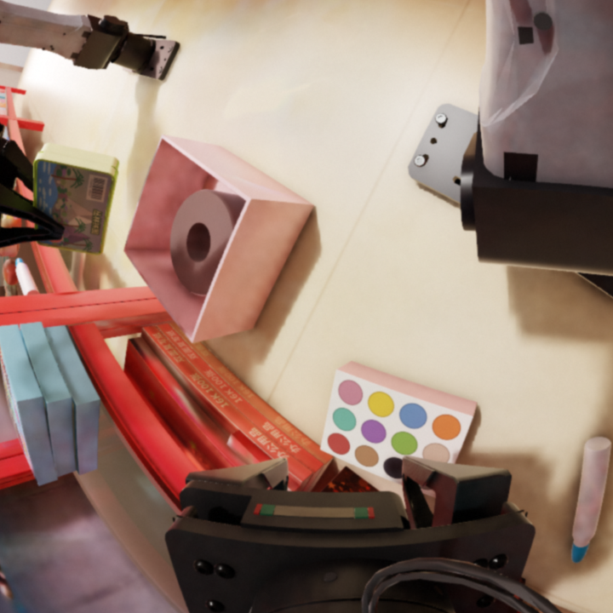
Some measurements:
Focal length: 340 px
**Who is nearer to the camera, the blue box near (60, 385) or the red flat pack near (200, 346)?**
blue box

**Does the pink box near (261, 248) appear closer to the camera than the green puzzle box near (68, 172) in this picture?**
Nope.

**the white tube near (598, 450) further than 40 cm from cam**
Nope.

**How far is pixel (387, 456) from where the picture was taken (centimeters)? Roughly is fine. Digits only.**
27

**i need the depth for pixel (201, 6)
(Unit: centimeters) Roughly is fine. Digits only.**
38

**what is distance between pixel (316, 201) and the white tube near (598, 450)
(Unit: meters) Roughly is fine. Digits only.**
0.33

